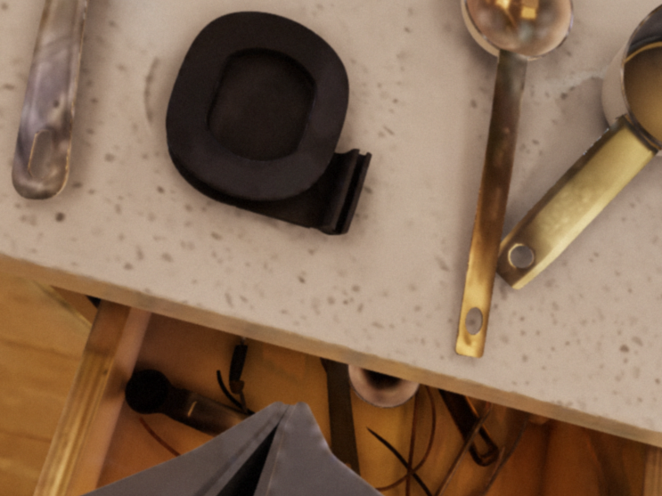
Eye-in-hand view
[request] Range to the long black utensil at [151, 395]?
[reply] 12.4 inches.
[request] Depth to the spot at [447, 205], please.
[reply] 8.3 inches.
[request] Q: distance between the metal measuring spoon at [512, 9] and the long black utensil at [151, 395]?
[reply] 9.8 inches.
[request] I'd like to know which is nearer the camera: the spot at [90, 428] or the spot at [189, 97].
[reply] The spot at [189, 97].
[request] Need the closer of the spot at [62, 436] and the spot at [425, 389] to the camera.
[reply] The spot at [62, 436].
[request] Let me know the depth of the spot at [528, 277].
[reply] 8.1 inches.
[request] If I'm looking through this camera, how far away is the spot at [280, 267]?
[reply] 7.6 inches.
